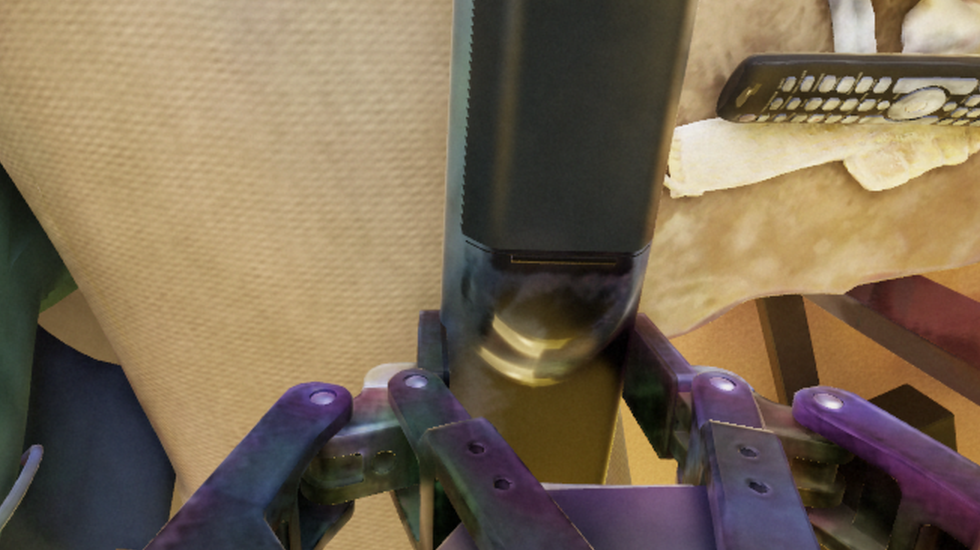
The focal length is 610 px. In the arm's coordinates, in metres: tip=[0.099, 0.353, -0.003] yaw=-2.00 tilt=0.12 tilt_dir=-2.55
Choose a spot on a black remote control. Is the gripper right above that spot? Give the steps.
Black remote control: at (971, 89)
Going straight down, the gripper lands at: (486, 264)
Gap right in the image ≈ 0.280 m
Gap up in the image ≈ 0.054 m
Image right, in the arm's axes = (cos(yaw), sin(yaw)) = (cos(-2.00), sin(-2.00)) = (-0.416, -0.909)
Image up, in the arm's axes = (-sin(yaw), cos(yaw)) = (0.909, -0.416)
Move = gap right × image right + gap up × image up = 0.280 × (-0.416, -0.909) + 0.054 × (0.909, -0.416) = (-0.067, -0.277) m
Goal = tip + move = (0.099, 0.353) + (-0.067, -0.277) = (0.032, 0.076) m
Length of the move = √((-0.067)² + (-0.277)²) = 0.285 m
Lined up (within 0.02 m)? 0.285 ≥ 0.02, so no
